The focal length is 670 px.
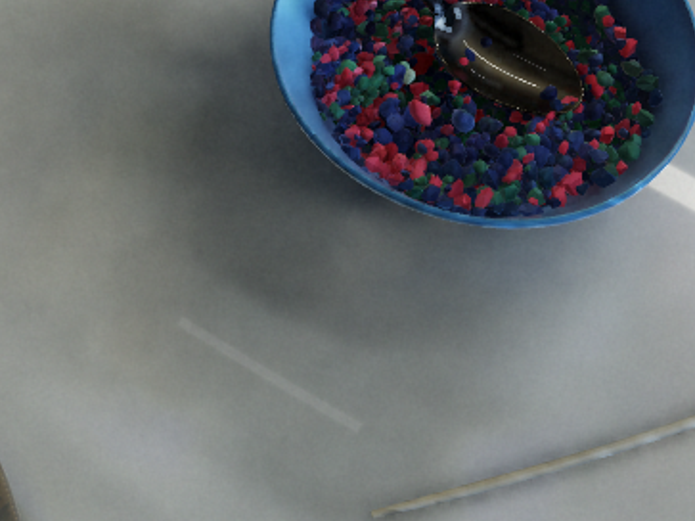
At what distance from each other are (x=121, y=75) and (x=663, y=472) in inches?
12.79

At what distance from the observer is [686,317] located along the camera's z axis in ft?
0.887

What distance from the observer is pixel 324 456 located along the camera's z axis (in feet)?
0.878

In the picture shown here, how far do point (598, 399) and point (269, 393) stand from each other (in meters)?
0.139

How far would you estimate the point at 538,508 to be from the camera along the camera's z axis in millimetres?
253

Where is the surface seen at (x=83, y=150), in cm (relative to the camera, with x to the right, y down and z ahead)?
(-13.5, -5.7, 32.4)

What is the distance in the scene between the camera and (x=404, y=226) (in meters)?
0.295

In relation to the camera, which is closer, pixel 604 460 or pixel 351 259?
pixel 604 460

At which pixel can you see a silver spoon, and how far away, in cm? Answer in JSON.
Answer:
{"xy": [504, 83], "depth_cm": 27.3}

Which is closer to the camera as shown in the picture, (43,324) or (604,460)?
(604,460)

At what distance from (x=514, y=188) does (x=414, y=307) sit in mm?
68

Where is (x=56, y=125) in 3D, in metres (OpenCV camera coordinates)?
(-0.154, -0.073, 0.331)

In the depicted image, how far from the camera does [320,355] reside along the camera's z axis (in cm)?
28.1

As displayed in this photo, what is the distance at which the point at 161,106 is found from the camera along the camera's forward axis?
327 millimetres

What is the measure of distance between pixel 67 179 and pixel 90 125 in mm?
31

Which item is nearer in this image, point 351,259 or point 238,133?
point 351,259

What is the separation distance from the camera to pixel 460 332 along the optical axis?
278 millimetres

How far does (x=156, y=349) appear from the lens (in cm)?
28.8
